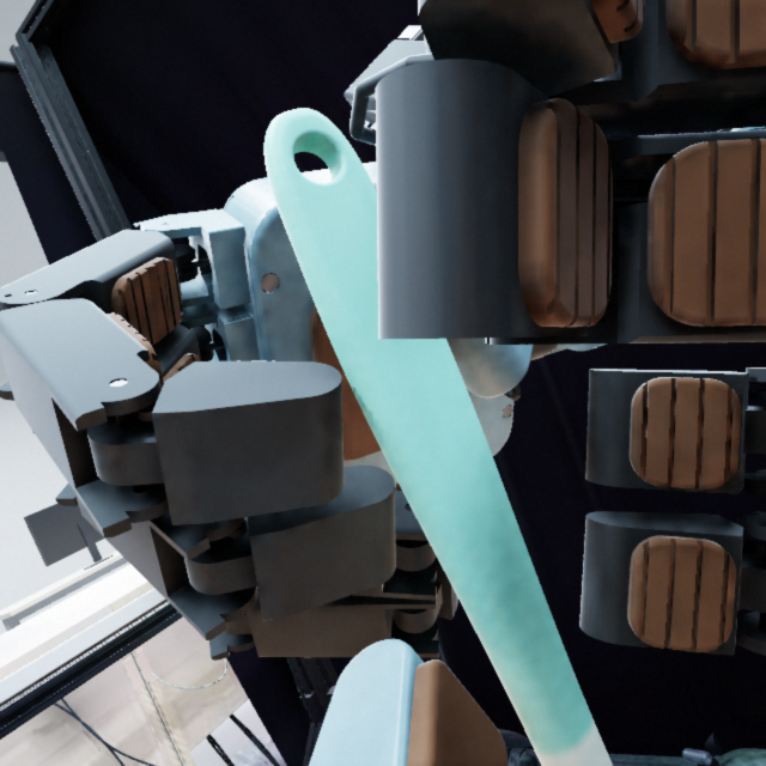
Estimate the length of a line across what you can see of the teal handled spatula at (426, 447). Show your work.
True size ≈ 1.5 cm
Opposite edges: (390, 465), (479, 423)
Size in the image = √((479 − 390)² + (465 − 423)²) = 98 px
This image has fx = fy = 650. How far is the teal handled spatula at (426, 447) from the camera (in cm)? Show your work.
Depth = focal length × true size ÷ size in the image = 650 × 1.5 ÷ 98 = 9.9 cm
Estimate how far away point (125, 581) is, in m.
1.834
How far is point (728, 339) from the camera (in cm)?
6.5
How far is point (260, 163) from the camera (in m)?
1.502
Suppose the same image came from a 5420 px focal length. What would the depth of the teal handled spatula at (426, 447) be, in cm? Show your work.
Depth = focal length × true size ÷ size in the image = 5420 × 1.5 ÷ 98 = 83.0 cm
